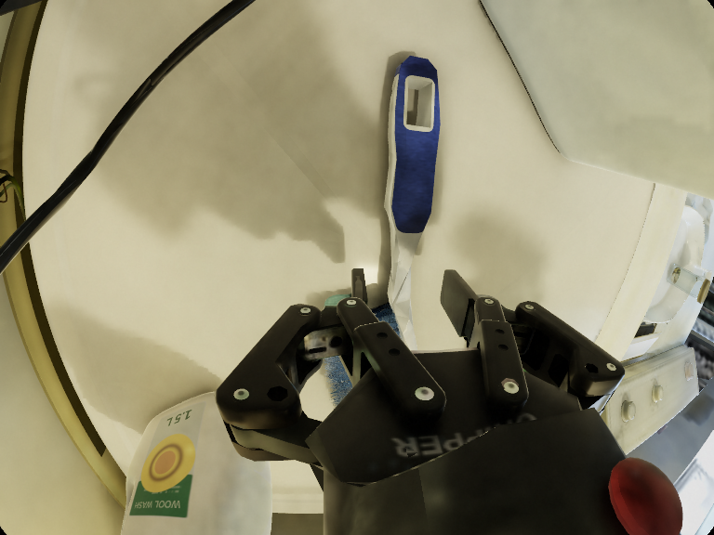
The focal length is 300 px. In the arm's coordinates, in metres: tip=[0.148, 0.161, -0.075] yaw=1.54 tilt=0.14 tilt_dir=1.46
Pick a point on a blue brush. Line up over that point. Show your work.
Blue brush: at (404, 147)
Spot straight below the gripper: (399, 276)
Error right in the picture ≈ -0.002 m
Error up in the picture ≈ 0.075 m
Picture right, in the arm's axes = (cos(yaw), sin(yaw)) = (cos(1.54), sin(1.54)) = (0.031, 1.000)
Picture up, in the arm's axes = (-sin(yaw), cos(yaw)) = (-1.000, 0.031)
Move = error right × picture right + error up × picture up = -0.002 × (0.031, 1.000) + 0.075 × (-1.000, 0.031) = (-0.075, 0.000) m
Target = tip + move = (0.148, 0.161) + (-0.075, 0.000) = (0.073, 0.161) m
Length of the move = √((-0.075)² + 0.000²) = 0.075 m
Already lined up (within 0.02 m)? 0.075 ≥ 0.02, so no
